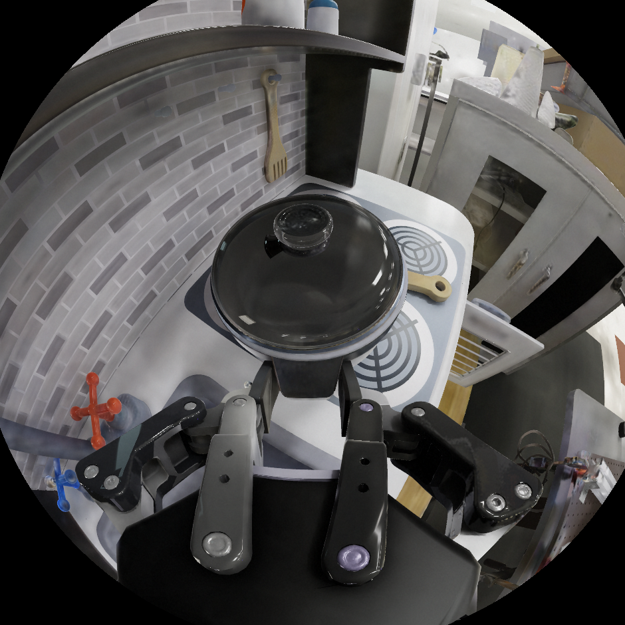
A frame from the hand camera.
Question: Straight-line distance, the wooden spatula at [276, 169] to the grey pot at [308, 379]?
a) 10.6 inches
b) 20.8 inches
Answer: a) 10.6 inches

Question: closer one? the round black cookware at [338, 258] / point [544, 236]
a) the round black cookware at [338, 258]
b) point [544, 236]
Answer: a) the round black cookware at [338, 258]

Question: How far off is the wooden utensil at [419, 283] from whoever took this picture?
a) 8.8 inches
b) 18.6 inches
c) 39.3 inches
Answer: a) 8.8 inches

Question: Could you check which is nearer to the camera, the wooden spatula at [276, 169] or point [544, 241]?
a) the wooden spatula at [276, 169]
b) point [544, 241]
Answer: a) the wooden spatula at [276, 169]

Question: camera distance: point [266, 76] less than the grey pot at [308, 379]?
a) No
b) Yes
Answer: a) No

